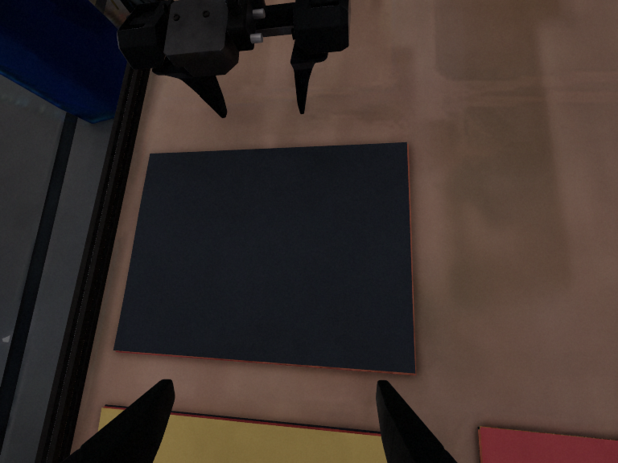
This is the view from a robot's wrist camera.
> Quick check: fingertips to the dark navy paper at pixel (x=290, y=242), along the approach axis, how far?
About 20.8 cm, forward only.
> Quick check: fingertips to the spot at (x=341, y=196), along the approach axis, how far?
About 22.6 cm, forward only.
> Quick check: fingertips to the spot at (x=435, y=345), along the approach axis, how far?
About 13.9 cm, forward only.
> Quick check: fingertips to the spot at (x=363, y=419), along the approach axis, how far?
About 11.3 cm, forward only.
> Does the direction the gripper faces take it within 2.8 cm of the spot at (x=341, y=196)?
no
> With depth held fixed, what translation aligns the gripper with the spot at (x=363, y=419)?
Roughly 6.2 cm right and 14.9 cm down.
